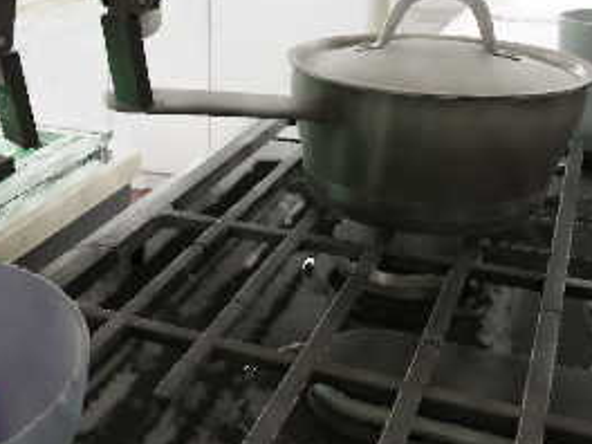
The distance of the spot at pixel (3,158) from the pot at pixel (380,185) is about 41.6 cm.
Seen from the camera, the pot at pixel (380,185) lies at a depth of 56.6 cm.
The distance from the stove grate at pixel (193,180) to the spot at pixel (200,202) is 5.7 cm.
A straight line from the spot at pixel (162,371) to the spot at pixel (247,205) would be 15.5 cm long.
Measured in 3D, the distance from the spot at pixel (330,436) to the spot at pixel (28,308) is 19.8 cm.
The estimated depth of the stove grate at pixel (193,180) from the camera is 66.3 cm.
The camera's distance to the spot at pixel (162,371) comes out to 51.1 cm.
Of the two, the spot at pixel (330,436) and the spot at pixel (28,308), the one nearest the camera is the spot at pixel (28,308).
